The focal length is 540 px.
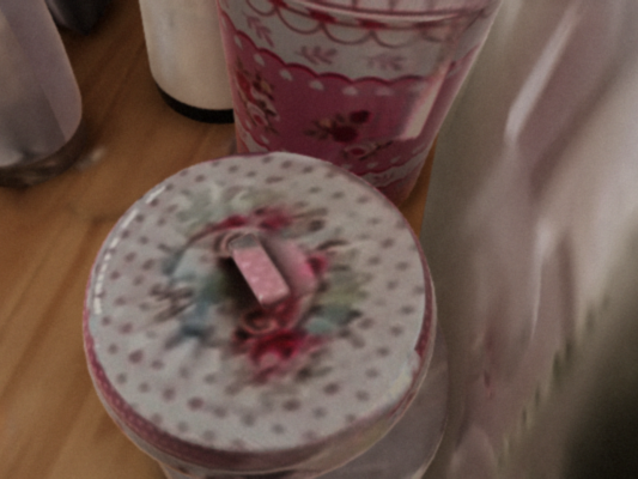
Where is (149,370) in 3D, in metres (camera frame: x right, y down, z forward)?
(-0.049, 0.038, 0.156)

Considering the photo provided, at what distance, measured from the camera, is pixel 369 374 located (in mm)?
158

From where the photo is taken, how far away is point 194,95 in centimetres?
34.6

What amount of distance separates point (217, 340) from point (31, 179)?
0.760ft

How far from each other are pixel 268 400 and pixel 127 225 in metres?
0.078

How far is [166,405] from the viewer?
152mm

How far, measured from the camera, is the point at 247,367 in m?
0.156

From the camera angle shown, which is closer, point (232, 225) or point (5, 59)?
point (232, 225)

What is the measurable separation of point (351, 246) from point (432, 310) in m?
0.034

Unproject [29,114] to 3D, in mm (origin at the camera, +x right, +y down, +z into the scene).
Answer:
(-154, -66, 285)

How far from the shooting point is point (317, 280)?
0.171 m

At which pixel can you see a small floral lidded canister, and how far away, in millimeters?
(244, 337), 160 millimeters

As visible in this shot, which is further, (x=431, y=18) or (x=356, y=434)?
(x=431, y=18)

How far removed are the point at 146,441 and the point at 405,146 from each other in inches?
7.17

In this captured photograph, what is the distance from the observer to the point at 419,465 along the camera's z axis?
0.818 feet

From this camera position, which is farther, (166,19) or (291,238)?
(166,19)

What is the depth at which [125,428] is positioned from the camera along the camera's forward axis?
159 millimetres

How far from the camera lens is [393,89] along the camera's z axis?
0.225 meters
